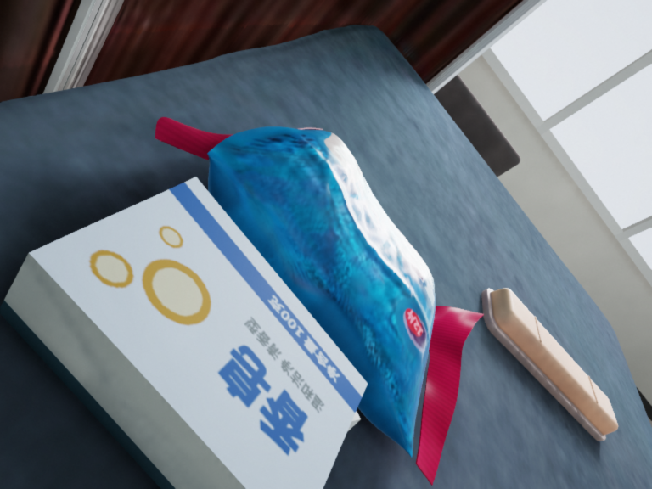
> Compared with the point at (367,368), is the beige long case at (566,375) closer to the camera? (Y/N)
N.
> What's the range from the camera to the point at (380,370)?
About 0.177m.
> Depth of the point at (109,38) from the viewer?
About 0.754m.
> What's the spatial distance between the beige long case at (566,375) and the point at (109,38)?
About 0.901m.
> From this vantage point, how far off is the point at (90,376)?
About 0.107m.
